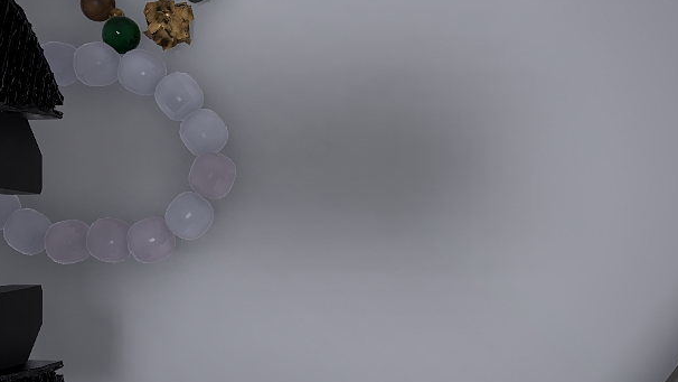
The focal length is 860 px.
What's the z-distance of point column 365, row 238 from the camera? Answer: 0.234 m.
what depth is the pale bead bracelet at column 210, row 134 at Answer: 0.227 m.
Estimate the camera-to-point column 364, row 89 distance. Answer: 0.236 m.
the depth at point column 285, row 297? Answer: 0.235 m.
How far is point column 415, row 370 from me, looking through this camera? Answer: 0.231 m.
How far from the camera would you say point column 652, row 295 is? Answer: 0.227 m.
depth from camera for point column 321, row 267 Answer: 0.234 m.
